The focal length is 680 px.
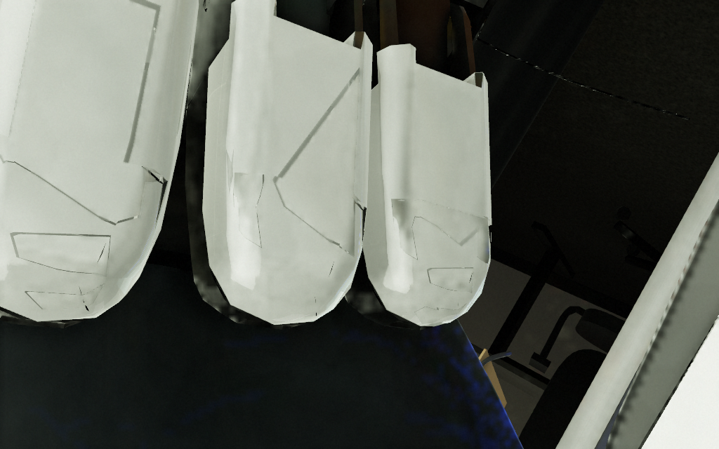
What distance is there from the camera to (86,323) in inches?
3.30

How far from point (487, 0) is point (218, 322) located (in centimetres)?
7.7

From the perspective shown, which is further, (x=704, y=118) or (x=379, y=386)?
(x=704, y=118)

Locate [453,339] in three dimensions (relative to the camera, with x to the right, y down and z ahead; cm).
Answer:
(1.7, 2.0, 11.9)

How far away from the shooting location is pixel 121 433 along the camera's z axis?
74 millimetres

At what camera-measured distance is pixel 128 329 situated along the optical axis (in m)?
0.086

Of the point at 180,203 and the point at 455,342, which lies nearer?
the point at 180,203

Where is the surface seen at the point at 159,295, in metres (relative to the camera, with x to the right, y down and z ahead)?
(-0.027, 0.010, 0.093)

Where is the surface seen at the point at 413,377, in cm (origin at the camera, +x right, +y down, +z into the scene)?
(0.8, 2.3, 10.4)

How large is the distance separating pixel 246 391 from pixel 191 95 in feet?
0.125

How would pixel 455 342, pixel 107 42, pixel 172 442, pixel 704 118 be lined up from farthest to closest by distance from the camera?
1. pixel 704 118
2. pixel 455 342
3. pixel 172 442
4. pixel 107 42

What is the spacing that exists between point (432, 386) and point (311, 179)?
5.2 centimetres

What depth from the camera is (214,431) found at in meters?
0.081

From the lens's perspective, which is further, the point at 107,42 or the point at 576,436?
the point at 576,436

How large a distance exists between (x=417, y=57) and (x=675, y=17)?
165.2cm

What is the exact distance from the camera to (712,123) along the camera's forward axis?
1.810 m

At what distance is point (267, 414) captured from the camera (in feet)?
0.285

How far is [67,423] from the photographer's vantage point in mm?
73

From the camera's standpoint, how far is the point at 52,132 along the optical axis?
5.2 centimetres

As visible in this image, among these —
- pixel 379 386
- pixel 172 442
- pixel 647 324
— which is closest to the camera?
pixel 172 442

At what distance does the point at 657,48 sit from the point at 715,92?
0.615ft

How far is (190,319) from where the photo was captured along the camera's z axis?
9.3 cm
